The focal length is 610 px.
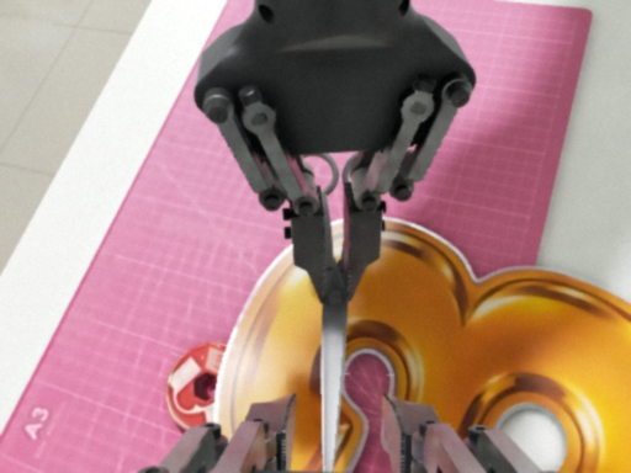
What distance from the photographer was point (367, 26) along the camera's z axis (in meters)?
0.175

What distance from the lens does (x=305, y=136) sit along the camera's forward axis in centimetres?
21.0

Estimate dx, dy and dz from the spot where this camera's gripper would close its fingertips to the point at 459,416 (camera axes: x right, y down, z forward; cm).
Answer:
(7.4, 4.1, 11.9)

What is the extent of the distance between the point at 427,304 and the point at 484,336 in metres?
0.040

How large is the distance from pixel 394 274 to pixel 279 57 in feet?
0.747

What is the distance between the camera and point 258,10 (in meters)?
0.184

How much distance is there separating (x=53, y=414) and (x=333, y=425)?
24.5 cm

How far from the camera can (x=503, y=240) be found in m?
0.396

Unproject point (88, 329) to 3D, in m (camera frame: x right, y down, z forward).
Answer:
(-0.160, 0.065, 0.428)

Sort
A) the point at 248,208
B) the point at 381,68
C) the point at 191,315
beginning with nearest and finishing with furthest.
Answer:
the point at 381,68 → the point at 191,315 → the point at 248,208

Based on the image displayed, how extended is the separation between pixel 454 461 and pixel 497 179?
1.024ft

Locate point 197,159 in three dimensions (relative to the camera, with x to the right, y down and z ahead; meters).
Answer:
(-0.092, -0.060, 0.474)

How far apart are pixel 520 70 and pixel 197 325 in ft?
0.979

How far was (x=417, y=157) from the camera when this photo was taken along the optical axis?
0.212 metres

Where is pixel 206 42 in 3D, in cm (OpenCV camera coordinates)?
(-9.5, -16.8, 52.7)

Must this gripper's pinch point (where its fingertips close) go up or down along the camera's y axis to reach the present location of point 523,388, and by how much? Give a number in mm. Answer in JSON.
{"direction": "down", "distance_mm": 24}

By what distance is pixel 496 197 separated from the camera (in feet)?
1.347

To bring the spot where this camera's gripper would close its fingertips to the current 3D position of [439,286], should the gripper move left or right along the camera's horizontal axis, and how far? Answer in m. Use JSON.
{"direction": "right", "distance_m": 0.070}

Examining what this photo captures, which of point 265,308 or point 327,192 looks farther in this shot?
point 265,308

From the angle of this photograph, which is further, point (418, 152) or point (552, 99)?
point (552, 99)

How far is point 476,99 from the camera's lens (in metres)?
0.448

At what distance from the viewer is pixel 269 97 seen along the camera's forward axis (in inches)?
7.85

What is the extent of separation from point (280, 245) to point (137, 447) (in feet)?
0.526

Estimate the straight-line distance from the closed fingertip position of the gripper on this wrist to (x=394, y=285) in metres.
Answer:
0.167

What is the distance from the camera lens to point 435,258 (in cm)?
39.4

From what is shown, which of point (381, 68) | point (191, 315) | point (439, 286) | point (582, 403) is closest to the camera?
point (381, 68)

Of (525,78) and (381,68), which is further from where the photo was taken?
(525,78)
